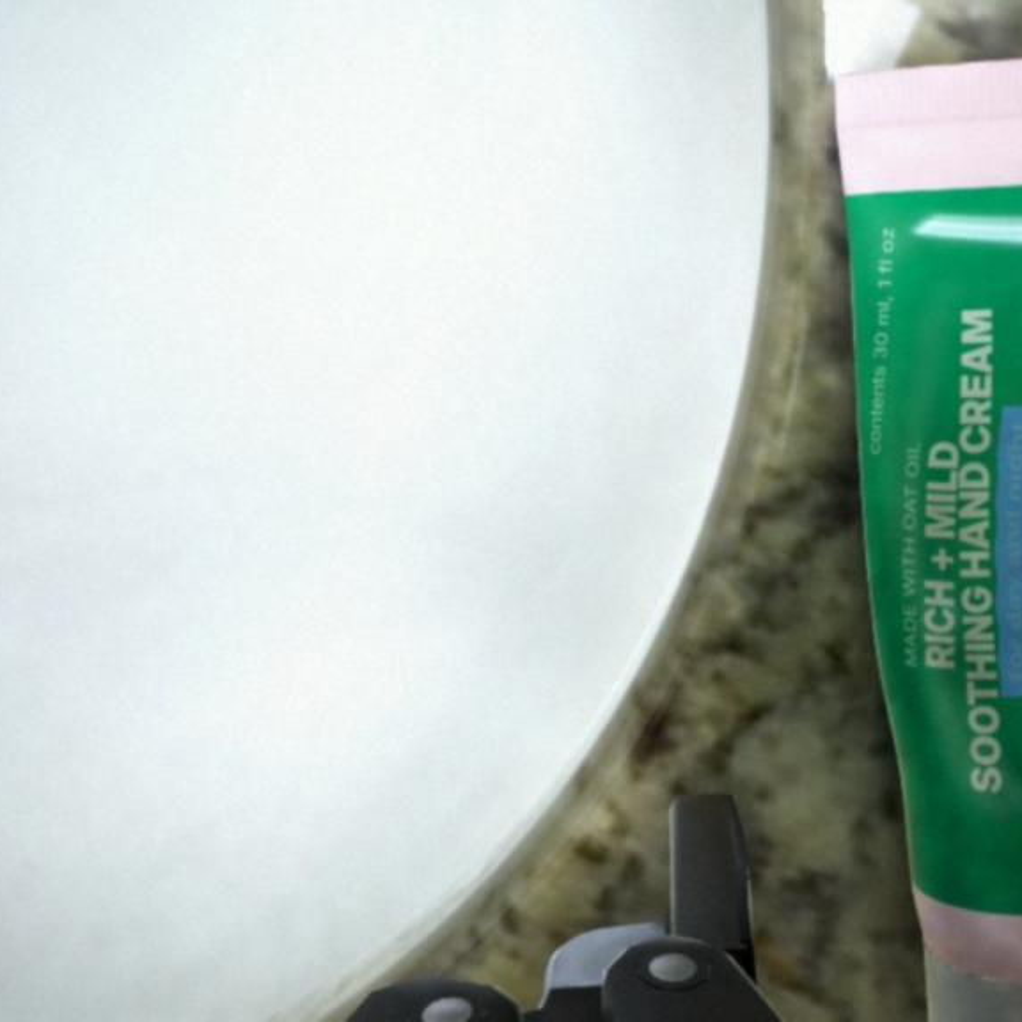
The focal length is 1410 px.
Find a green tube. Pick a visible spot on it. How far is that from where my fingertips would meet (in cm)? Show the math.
Where the fingertips would meet: at (942, 855), depth ≈ 16.5 cm
Green tube: at (998, 208), depth ≈ 14.9 cm
Ahead = object depth - fingertip depth = 14.9 - 16.5 = -1.6 cm
Right of the fingertips ≈ 0.2 cm
Down from the fingertips ≈ -7.2 cm
Straight-line distance = √(ahead² + right² + down²) = √((-1.6)² + 0.2² + (-7.2)²) = 7.4 cm
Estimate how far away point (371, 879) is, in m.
0.236
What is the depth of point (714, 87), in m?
0.232
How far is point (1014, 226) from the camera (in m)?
0.149
